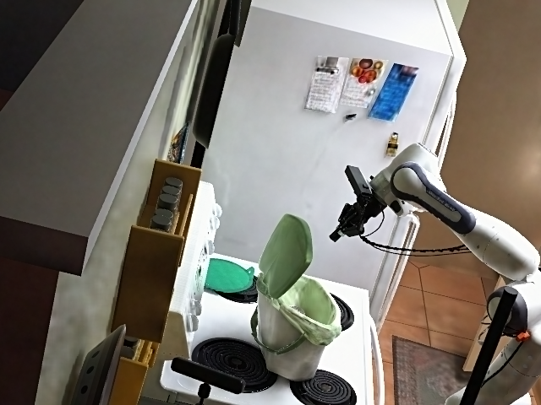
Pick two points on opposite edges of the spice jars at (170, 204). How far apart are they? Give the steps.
Actual span ≈ 4.6 cm
Opposite edges: (157, 201), (178, 207)
Apparent span = √((178 − 157)² + (207 − 201)²) = 22 px
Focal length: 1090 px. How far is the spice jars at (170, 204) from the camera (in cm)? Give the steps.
Depth = focal length × actual span / apparent span = 1090 × 4.6 / 22 = 227.9 cm
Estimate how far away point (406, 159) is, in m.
2.827
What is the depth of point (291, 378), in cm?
300.7
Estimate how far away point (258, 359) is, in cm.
307.1
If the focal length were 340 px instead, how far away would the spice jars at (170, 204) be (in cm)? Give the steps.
Depth = focal length × actual span / apparent span = 340 × 4.6 / 22 = 71.1 cm
